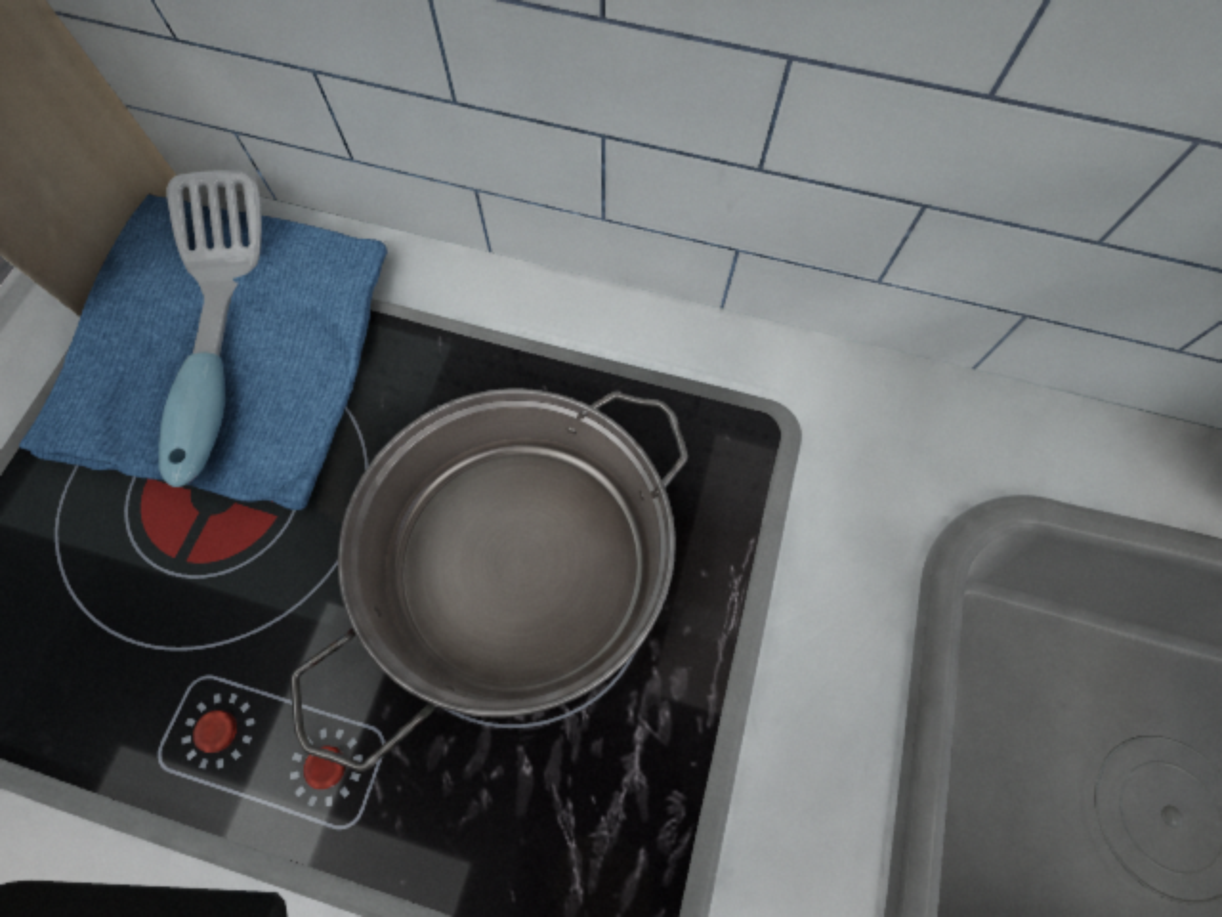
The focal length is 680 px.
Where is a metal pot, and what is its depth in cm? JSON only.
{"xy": [514, 575], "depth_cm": 23.0}
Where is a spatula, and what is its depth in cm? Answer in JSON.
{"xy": [205, 388], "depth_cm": 24.3}
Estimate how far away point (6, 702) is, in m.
0.216
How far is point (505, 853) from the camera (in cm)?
20.1
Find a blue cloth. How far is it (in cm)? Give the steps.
Location: (291, 291)
Edge pixels: (221, 348), (354, 382)
Apparent size = sqrt((354 - 221)**2 + (382 - 348)**2) = 137 px
Real size ~ 5.4 cm
Distance = focal length * real size / apparent size = 680 * 5.4 / 137 = 26.8 cm
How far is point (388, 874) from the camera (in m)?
0.199
